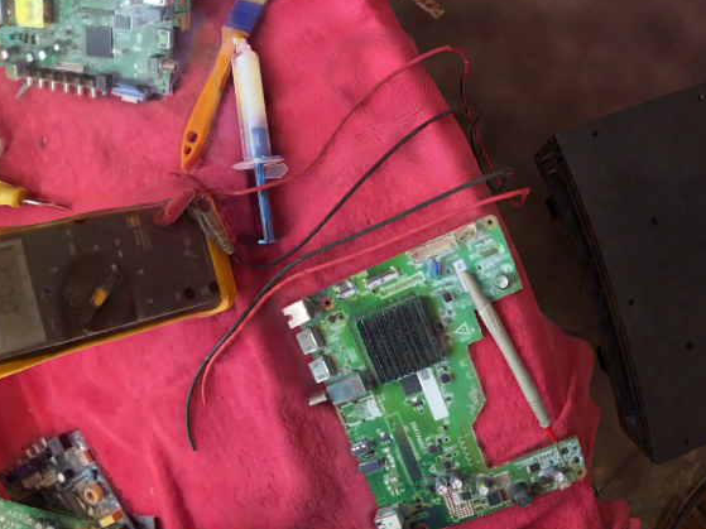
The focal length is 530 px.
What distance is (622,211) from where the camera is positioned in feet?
2.251

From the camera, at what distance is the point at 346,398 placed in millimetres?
350

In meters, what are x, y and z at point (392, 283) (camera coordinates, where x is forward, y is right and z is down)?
(0.354, 0.026, 0.012)

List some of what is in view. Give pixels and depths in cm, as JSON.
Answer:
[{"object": "green circuit board", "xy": [403, 432], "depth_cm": 35.2}, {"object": "yellow multimeter", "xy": [149, 260], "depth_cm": 31.5}, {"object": "looping cable", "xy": [695, 496], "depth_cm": 47.3}, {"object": "dark circuit board", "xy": [52, 471], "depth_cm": 41.0}]

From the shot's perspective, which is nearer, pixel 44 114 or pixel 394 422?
pixel 394 422

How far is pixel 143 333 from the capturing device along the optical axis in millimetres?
391

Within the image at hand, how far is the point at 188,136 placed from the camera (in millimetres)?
374

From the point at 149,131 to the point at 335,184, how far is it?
0.155m

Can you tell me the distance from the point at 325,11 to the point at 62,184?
0.849 feet

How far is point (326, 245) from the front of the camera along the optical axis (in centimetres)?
36.0

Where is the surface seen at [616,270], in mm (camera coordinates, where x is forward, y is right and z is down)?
(689, 377, -3)

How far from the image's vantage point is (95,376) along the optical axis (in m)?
0.398

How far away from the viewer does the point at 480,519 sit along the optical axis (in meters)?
0.344

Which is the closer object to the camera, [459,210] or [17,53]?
[459,210]

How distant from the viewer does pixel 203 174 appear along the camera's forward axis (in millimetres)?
376

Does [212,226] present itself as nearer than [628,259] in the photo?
Yes

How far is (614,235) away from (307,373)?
1.748 ft

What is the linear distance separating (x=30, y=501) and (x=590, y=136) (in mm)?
824
